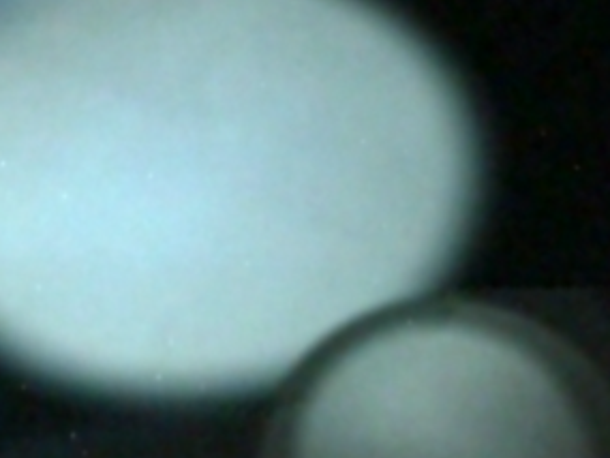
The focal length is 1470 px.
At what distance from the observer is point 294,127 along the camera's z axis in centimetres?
11.4

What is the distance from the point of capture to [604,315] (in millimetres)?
108

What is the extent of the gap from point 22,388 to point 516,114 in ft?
0.141

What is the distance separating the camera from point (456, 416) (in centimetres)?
10.4

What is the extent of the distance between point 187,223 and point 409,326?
0.018 metres

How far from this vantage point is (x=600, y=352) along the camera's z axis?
0.106 m

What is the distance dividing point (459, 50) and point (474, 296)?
21mm

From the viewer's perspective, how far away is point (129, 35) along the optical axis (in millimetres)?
117

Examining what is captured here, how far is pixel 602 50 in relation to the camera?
0.116 meters

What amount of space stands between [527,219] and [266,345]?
22 mm

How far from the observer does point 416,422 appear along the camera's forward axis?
0.104 meters

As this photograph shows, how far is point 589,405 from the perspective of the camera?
105mm

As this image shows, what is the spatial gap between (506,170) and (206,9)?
0.027 m

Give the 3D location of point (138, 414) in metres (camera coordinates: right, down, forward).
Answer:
(-0.012, 0.013, 0.104)

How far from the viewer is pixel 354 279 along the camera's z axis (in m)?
0.109

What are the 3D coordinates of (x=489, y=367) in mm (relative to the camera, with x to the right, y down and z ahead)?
(13, 10, 106)

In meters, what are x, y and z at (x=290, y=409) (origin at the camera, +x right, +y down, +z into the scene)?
(-0.001, 0.013, 0.105)
